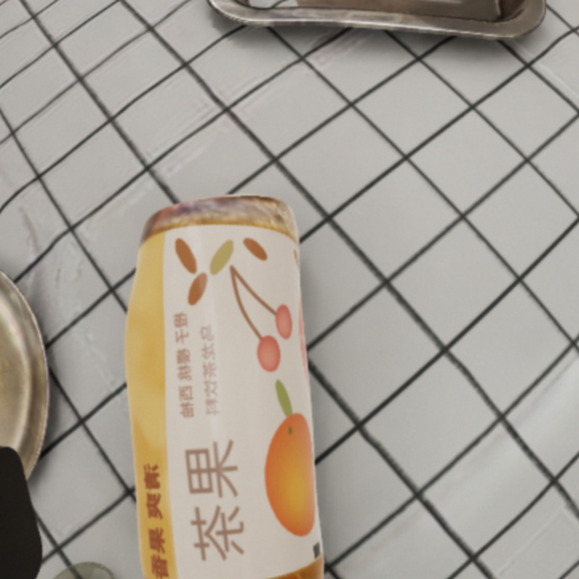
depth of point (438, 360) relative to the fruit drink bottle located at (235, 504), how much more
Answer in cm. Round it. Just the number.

6

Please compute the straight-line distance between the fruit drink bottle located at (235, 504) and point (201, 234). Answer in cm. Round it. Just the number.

8

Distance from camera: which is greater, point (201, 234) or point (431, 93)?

point (431, 93)

